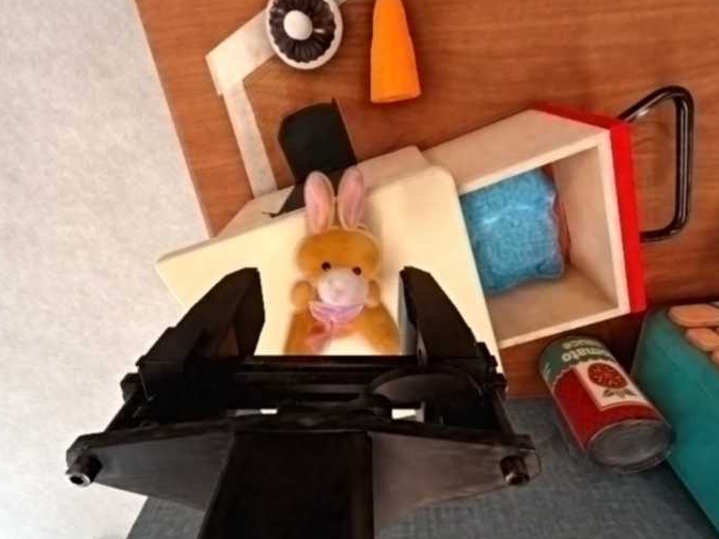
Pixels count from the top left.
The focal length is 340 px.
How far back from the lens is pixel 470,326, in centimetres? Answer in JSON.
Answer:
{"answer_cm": 19.0}
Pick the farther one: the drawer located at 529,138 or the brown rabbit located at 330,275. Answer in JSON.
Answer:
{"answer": "drawer"}
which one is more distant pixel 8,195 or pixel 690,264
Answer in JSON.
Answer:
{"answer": "pixel 8,195"}
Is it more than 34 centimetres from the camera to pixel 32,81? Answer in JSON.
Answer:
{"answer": true}
